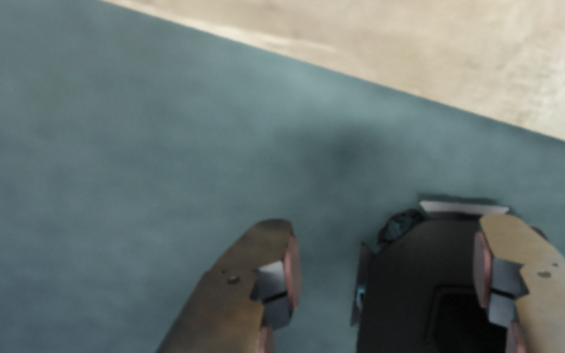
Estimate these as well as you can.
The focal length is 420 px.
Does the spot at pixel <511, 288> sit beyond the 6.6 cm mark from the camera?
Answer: yes
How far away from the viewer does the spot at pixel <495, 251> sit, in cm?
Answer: 16.3 cm
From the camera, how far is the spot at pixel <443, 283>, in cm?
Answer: 96.7 cm
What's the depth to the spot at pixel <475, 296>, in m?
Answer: 0.948 m
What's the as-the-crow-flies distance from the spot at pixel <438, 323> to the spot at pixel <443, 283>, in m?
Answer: 0.098 m
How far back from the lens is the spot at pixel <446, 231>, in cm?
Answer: 92.3 cm
